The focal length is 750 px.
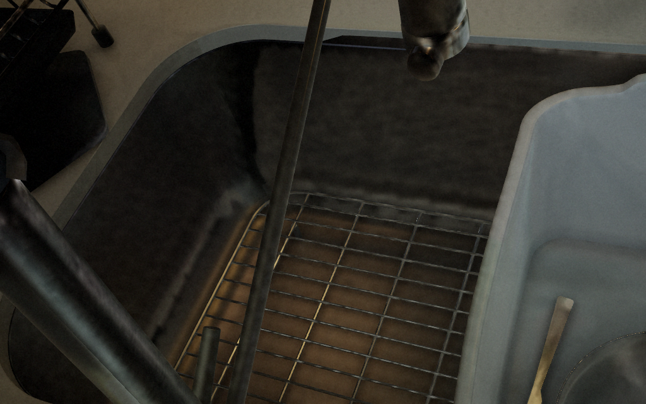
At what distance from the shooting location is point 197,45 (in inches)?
30.30

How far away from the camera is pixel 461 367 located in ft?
1.66

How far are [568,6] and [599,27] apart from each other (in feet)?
0.13

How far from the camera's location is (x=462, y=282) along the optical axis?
2.554ft

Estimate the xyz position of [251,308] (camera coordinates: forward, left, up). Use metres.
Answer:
(0.279, 0.027, -0.039)

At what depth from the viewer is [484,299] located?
1.746 ft

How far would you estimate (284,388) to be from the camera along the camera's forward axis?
0.75 m

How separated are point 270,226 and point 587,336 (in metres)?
0.51

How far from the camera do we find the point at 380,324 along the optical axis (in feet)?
2.52

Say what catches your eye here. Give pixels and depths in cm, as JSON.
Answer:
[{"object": "metal utensil", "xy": [556, 322], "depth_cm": 71.2}, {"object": "sink grid", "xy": [287, 381], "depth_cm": 74.8}]

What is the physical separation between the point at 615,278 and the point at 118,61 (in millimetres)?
542

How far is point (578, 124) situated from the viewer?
65.7cm

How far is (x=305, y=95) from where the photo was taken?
288mm

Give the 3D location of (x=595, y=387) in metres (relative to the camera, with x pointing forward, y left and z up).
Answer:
(0.636, -0.230, -0.157)

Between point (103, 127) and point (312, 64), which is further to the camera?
point (103, 127)

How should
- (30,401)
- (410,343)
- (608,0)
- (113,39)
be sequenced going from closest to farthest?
(30,401) < (608,0) < (410,343) < (113,39)

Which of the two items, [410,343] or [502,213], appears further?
[410,343]

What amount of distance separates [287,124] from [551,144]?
0.44 m
